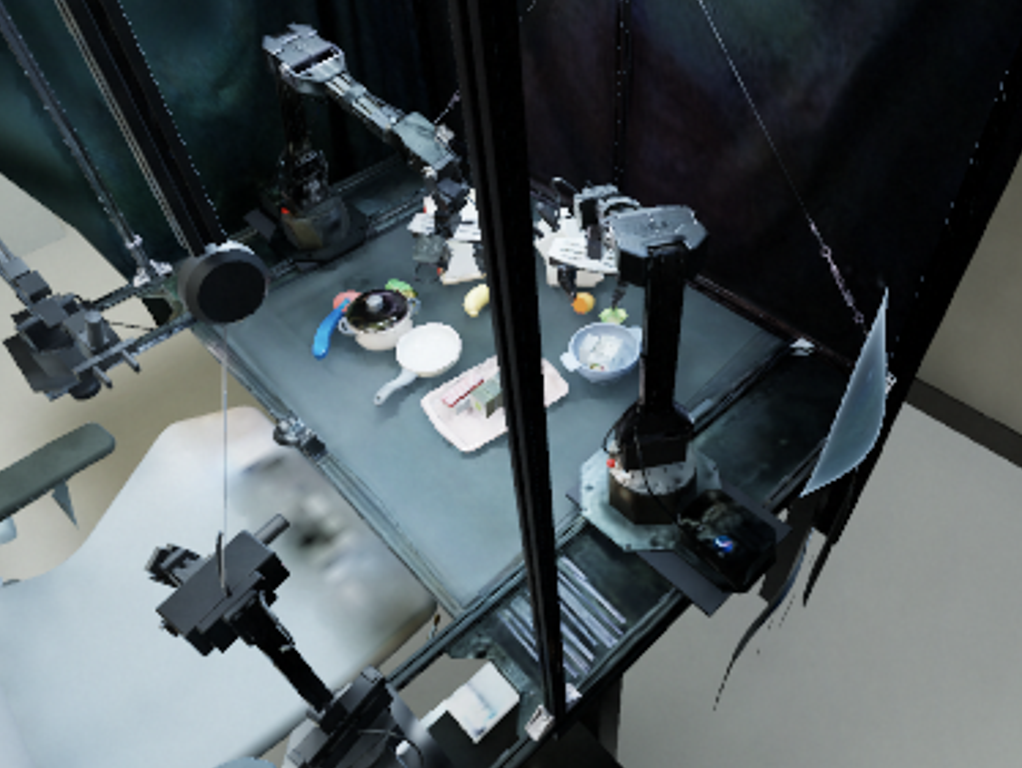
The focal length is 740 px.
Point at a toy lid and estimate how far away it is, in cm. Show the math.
Pixel: (364, 307)
Edges: (344, 311), (406, 311)
Apparent span = 406 - 344 = 62 px
Actual span ≈ 11.2 cm
Depth = focal length × actual span / apparent span = 740 × 11.2 / 62 = 133.7 cm
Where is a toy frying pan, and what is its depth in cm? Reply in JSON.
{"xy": [419, 348], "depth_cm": 134.7}
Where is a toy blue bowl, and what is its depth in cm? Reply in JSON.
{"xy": [608, 329], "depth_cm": 129.7}
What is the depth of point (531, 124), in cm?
155.3
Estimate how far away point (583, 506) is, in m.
1.075
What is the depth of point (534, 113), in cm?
152.6
